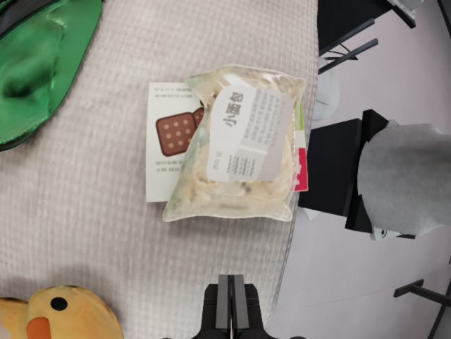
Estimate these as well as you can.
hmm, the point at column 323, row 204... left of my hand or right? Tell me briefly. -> Right, judging by the image.
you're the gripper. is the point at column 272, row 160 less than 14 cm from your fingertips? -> yes
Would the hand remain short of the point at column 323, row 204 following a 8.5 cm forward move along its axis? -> yes
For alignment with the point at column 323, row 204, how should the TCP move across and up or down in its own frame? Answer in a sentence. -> You'd move 14.2 cm right and 5.5 cm down.
